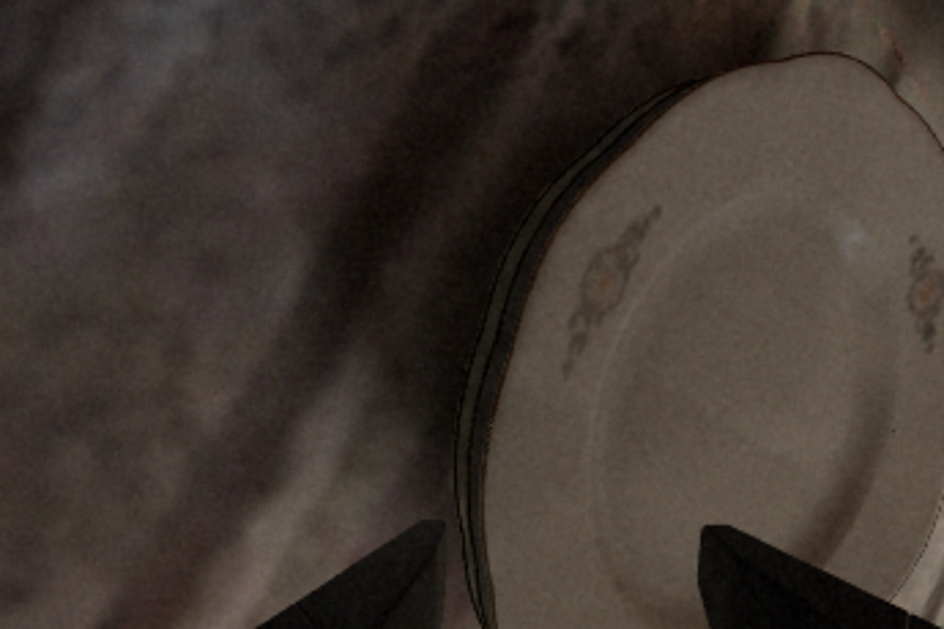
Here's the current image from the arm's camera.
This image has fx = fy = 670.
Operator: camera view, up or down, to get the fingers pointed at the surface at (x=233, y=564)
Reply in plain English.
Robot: Move the hand down.
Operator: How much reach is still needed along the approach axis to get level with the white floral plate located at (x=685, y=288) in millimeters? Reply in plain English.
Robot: Looks like 63 mm.
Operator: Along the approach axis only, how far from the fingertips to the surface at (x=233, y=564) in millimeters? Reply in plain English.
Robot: The surface at (x=233, y=564): 35 mm.
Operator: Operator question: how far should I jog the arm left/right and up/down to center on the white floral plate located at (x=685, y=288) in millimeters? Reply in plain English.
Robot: Shift 32 mm right and 35 mm up.
